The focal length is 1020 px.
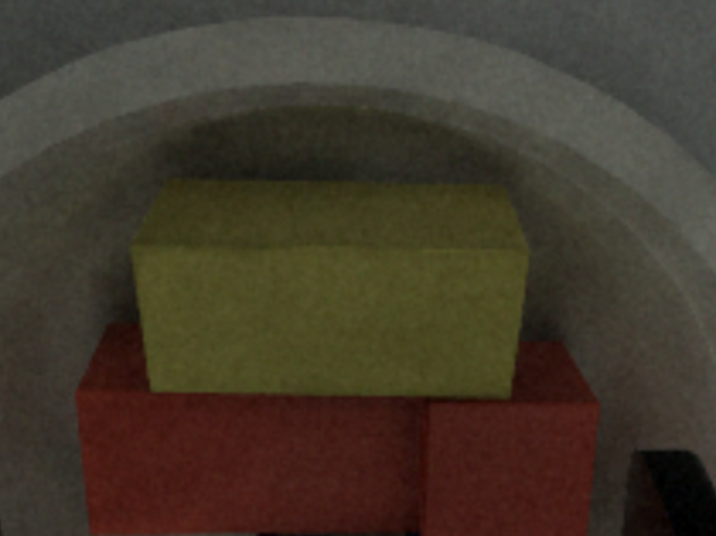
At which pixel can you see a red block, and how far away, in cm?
(543, 452), 17.1 cm

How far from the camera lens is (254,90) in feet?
0.423

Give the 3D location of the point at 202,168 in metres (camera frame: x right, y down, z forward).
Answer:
(-0.028, -0.017, 0.183)

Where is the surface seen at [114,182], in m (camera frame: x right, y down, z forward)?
(-0.042, -0.015, 0.179)

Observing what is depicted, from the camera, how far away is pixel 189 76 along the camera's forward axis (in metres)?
0.125

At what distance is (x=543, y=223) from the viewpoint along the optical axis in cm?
18.5

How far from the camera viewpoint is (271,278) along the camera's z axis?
15.6 centimetres

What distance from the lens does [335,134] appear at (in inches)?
7.07

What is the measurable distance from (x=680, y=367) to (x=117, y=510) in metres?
0.101

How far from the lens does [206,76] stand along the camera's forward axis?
0.412ft

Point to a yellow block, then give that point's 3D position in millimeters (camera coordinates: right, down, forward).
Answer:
(209,271), at (-22, 1, 155)

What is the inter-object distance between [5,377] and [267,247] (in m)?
0.065

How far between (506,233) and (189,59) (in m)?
0.059

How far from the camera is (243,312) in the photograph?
0.160 m

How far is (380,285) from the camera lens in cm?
15.6

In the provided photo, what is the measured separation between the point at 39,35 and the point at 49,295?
4.6 centimetres
